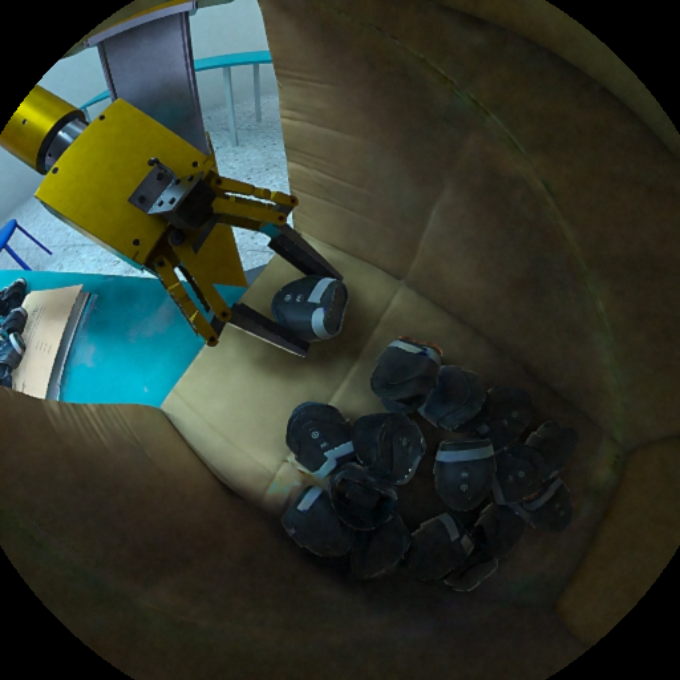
- Is the spot at pixel <623, 286> or the flat tan rectangle located at <49, 371> the nearer one?
- The spot at pixel <623, 286>
- How much distance separates the camera from the spot at pixel <174, 254>?
- 0.144 meters
- Give the depth of the spot at pixel <207, 581> relative to the camera.
- 0.097 meters
- What margin of depth does the spot at pixel <387, 579> have over the spot at pixel <347, 635>?
- 0.081 meters
- If I'm looking through this camera, how far away is the spot at pixel <500, 150>?
- 0.106 meters
- Give me the depth of the spot at pixel <596, 186>.
- 0.083 meters
